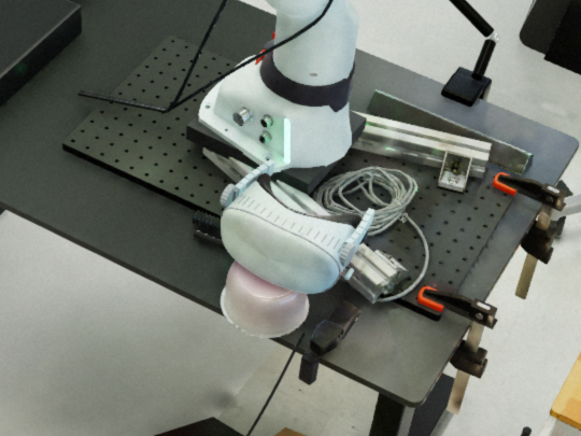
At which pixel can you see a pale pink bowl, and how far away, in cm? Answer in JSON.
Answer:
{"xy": [258, 304], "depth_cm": 176.6}

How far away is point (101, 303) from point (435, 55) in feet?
3.725

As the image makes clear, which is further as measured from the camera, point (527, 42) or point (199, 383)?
point (527, 42)

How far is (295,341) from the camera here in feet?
5.908

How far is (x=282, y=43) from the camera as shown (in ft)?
5.784

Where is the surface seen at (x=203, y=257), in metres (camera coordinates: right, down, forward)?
(-0.119, 0.055, 1.888)

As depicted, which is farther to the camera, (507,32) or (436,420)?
(507,32)

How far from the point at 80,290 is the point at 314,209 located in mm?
978

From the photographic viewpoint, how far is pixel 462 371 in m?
1.915

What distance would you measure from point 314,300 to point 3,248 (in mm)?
1141

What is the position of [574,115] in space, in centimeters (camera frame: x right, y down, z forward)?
(67.4, -24.3, 327.5)

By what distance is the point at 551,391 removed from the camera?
8.812 ft

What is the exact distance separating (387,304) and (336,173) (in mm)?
244

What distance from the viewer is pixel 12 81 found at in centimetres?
205.3

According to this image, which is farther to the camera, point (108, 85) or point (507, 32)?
point (507, 32)

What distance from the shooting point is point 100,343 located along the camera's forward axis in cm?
266.0

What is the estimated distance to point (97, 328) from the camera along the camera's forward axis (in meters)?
2.685

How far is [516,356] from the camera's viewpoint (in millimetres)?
2738
